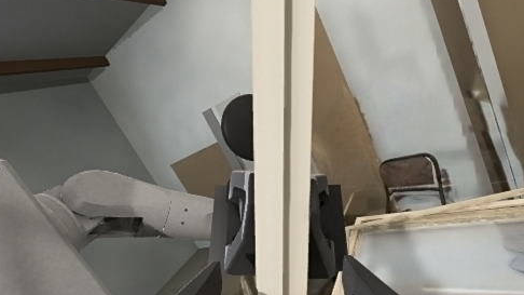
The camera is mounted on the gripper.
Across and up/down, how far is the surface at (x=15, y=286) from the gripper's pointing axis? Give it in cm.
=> 33.4 cm left; 17.6 cm down
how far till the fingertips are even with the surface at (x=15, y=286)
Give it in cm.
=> 15.5 cm
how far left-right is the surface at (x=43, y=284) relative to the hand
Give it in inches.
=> 12.6 in left
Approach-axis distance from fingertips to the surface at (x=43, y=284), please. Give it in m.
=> 0.172 m
